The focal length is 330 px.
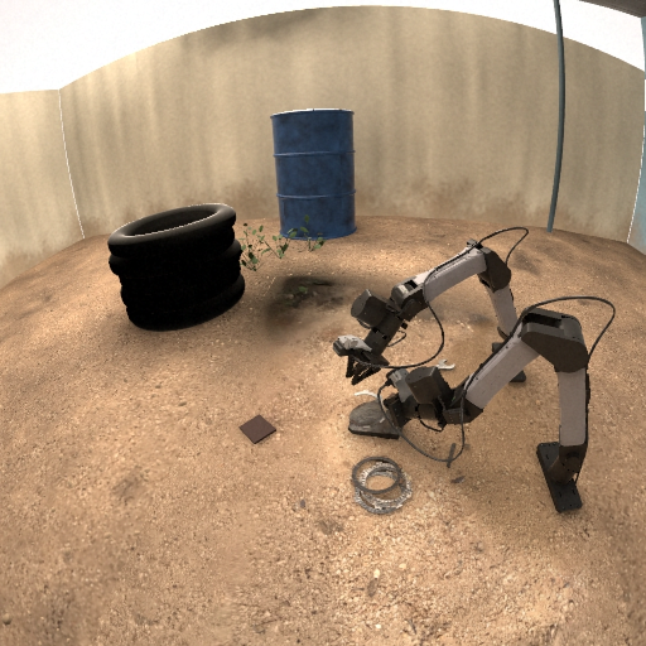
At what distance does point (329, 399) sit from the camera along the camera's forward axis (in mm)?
918

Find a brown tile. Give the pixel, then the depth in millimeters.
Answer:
(256, 430), 813 millimeters

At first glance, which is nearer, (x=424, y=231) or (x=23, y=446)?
(x=23, y=446)

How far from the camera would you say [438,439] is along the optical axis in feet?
2.52

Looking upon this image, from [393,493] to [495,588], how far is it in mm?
311

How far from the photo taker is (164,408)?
2.920ft

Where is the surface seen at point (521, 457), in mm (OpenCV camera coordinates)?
(492, 333, 668)

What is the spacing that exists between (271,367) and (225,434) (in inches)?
11.49

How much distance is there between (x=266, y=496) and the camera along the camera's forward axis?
2.154 ft

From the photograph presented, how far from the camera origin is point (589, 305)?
1299 mm

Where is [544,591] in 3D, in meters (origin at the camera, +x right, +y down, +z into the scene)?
(0.409, 0.495, 0.365)

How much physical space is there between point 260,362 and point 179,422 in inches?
13.16

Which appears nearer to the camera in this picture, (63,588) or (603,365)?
(63,588)

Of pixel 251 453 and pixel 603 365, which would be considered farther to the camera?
pixel 603 365

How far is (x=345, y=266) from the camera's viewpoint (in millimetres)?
1743

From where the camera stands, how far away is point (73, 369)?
1064mm

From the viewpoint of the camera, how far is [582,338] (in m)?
0.42

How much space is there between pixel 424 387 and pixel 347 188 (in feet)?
5.86
